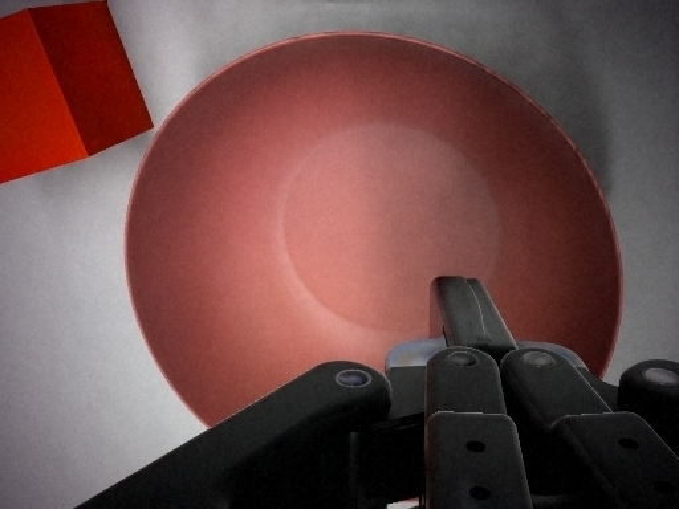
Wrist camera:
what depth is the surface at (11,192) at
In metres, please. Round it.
0.36 metres
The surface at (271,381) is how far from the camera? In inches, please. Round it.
13 inches
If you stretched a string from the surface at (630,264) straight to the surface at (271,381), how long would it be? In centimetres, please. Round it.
15 centimetres
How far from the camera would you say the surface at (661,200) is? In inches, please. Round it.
11 inches
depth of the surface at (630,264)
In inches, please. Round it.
12 inches
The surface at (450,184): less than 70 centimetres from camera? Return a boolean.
true
